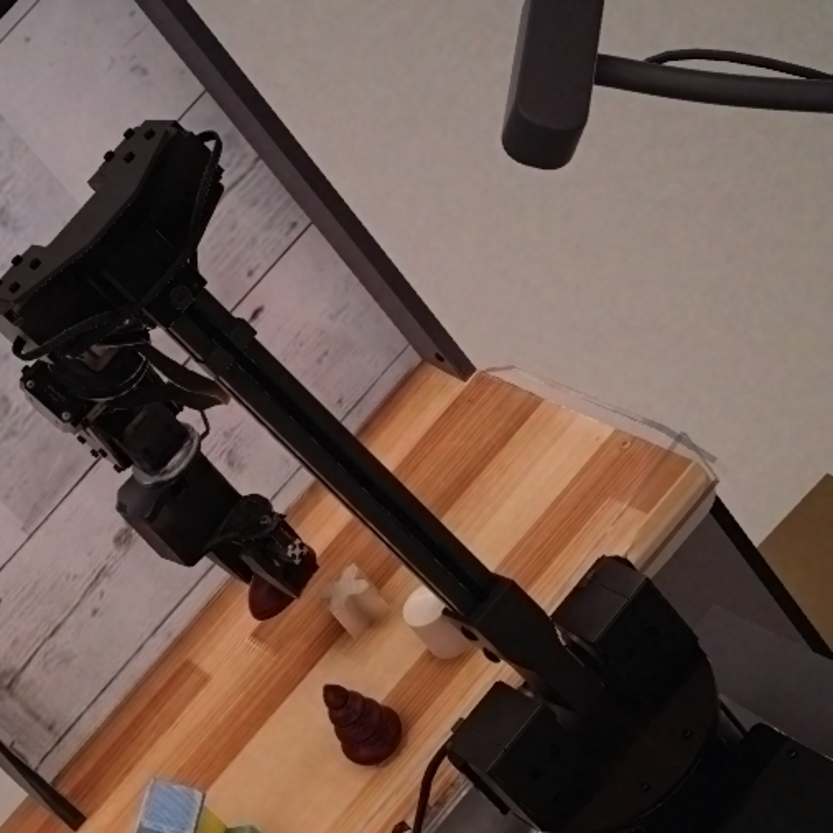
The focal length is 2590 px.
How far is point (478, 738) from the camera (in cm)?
105.6
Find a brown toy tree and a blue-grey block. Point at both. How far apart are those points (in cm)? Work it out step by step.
Brown toy tree: pixel (381, 735), depth ≈ 131.2 cm
Blue-grey block: pixel (163, 828), depth ≈ 127.6 cm
Difference in the image plane ≈ 11.8 cm
Depth difference = 131.2 − 127.6 = 3.6 cm
Distance = √(difference in the image plane² + depth difference²) = √(11.8² + 3.6²) = 12.3 cm
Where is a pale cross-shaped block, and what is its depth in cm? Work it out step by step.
Position in the image: (354, 588)
Edges: (338, 581), (370, 621)
Size in pixels = √((370 − 338)² + (621 − 581)²) = 51 px
True size ≈ 2.8 cm
Distance = focal length × true size ÷ size in pixels = 2590 × 2.8 ÷ 51 = 142.2 cm
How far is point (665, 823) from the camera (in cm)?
106.8
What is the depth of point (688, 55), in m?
0.970
